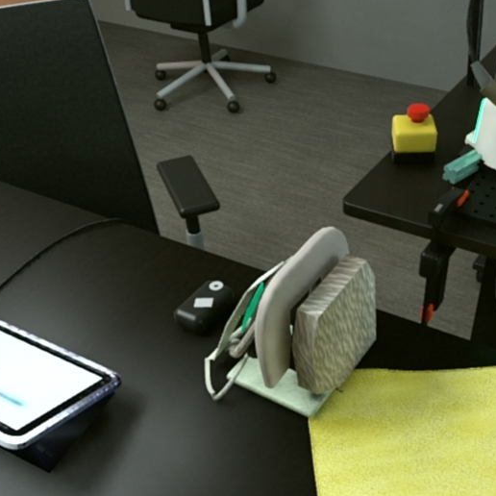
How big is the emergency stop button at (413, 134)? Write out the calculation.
Actual span ≈ 10.3 cm
Edge pixels: (413, 104), (413, 164)
Apparent span = 164 - 104 = 60 px
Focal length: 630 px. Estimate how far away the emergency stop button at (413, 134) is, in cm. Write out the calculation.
Distance from the camera = focal length × actual span / apparent span = 630 × 10.3 / 60 = 108.2 cm
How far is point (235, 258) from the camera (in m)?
2.36
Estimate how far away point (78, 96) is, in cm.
156.5
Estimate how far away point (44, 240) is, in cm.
121.6
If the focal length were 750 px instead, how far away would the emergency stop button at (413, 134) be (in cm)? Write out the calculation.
Distance from the camera = focal length × actual span / apparent span = 750 × 10.3 / 60 = 128.8 cm
